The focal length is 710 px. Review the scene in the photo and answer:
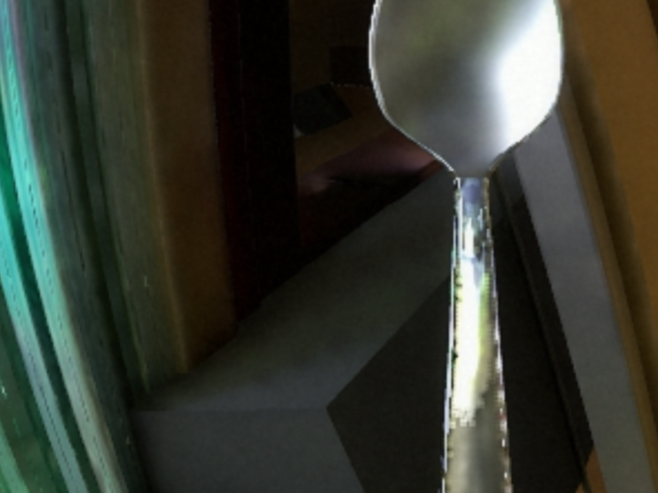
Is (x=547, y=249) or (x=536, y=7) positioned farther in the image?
(x=547, y=249)

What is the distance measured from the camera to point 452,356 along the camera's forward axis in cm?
11.1

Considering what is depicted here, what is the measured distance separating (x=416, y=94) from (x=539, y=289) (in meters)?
0.200

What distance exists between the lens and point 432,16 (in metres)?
0.135

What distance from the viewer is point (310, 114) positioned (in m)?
1.230

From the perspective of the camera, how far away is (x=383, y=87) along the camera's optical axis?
0.133m

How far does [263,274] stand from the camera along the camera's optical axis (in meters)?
0.304

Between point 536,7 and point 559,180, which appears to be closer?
point 536,7

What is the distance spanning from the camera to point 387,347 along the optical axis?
0.680ft

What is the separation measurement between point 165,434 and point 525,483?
0.143 m

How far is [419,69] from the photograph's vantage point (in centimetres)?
13.5

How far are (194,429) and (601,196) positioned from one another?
14.2 centimetres

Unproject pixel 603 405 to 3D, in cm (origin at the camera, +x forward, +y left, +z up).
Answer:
(20.0, -8.2, -4.8)

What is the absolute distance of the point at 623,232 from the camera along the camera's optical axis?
0.193m

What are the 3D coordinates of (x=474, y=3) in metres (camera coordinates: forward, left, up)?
(0.134, -0.028, 0.049)

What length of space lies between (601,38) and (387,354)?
11.6 centimetres
